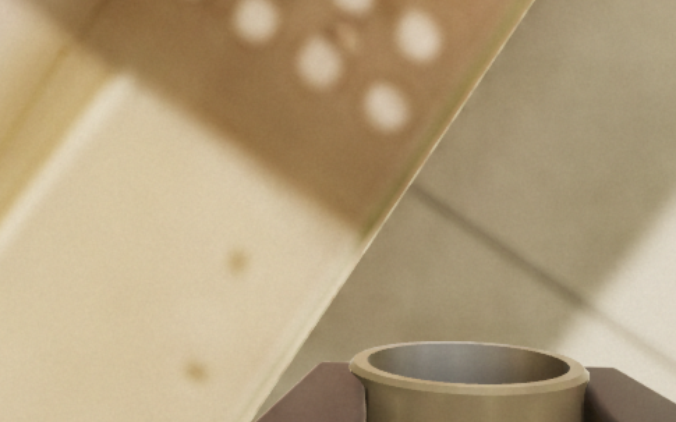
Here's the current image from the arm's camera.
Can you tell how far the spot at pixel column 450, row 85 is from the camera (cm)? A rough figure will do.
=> Looks like 20 centimeters.
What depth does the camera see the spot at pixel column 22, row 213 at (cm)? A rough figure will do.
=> Depth: 21 centimeters.
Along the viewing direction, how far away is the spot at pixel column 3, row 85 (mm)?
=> The camera is 208 millimeters from the spot at pixel column 3, row 85.
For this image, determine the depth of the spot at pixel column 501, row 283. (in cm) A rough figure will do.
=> About 26 centimeters.
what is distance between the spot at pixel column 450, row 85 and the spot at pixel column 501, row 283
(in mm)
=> Around 76 millimeters, point to point.
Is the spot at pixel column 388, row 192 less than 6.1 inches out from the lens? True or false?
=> False
